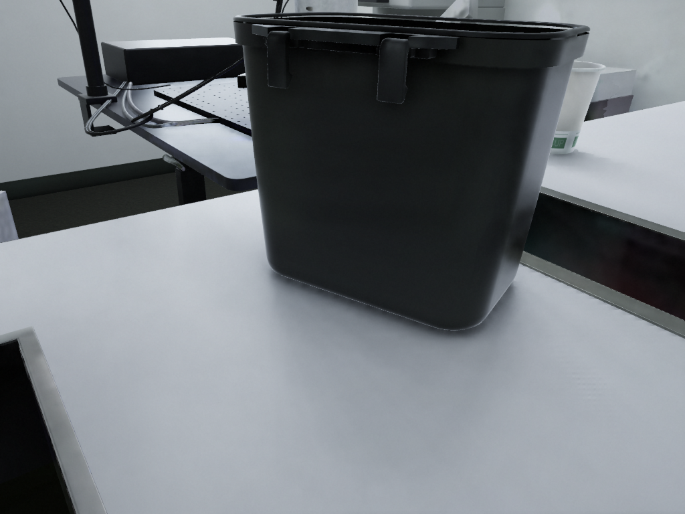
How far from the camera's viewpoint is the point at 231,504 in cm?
21.0

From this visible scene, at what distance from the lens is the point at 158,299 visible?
1.134 feet

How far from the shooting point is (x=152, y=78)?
1.381 metres

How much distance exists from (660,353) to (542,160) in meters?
0.128

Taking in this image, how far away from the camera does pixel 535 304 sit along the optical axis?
351 millimetres

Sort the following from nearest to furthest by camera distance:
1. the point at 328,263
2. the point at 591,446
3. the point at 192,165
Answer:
the point at 591,446 → the point at 328,263 → the point at 192,165

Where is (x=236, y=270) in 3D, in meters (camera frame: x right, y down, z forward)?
(-0.075, 0.010, 0.383)

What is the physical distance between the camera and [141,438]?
24.0cm

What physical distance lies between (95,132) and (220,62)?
663 mm

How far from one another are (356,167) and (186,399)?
15.0 cm

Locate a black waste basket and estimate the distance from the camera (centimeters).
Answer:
(379, 205), 30.2 centimeters

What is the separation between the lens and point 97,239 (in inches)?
16.72

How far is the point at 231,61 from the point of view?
1490 millimetres

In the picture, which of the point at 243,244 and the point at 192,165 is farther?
the point at 192,165

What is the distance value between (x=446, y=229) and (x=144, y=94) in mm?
1170

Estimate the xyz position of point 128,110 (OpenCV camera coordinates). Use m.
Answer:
(-0.440, -0.301, 1.107)

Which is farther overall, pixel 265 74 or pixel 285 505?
pixel 265 74

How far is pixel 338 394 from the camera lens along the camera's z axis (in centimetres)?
26.9
